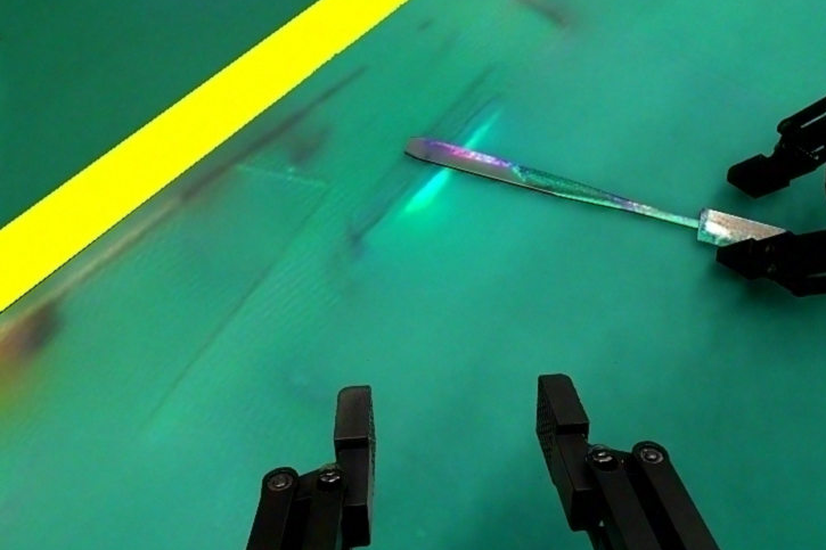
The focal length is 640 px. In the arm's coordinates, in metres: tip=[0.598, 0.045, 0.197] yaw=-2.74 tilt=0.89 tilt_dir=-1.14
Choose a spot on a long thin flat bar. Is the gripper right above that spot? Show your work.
Long thin flat bar: at (713, 226)
Spot straight below the gripper: (452, 466)
Gap right in the image ~ 0.127 m
Gap up in the image ~ 0.095 m
Image right, in the arm's axes = (cos(yaw), sin(yaw)) = (cos(-2.74), sin(-2.74)) = (-0.920, -0.391)
Image up, in the arm's axes = (-sin(yaw), cos(yaw)) = (0.391, -0.920)
Move = gap right * image right + gap up * image up = 0.127 * (-0.920, -0.391) + 0.095 * (0.391, -0.920) = (-0.080, -0.137) m
New position = tip + move = (0.598, 0.045) + (-0.080, -0.137) = (0.518, -0.092) m
Length of the move = sqrt((-0.080)**2 + (-0.137)**2) = 0.159 m
Lined up (within 0.02 m)? 0.159 >= 0.02, so no
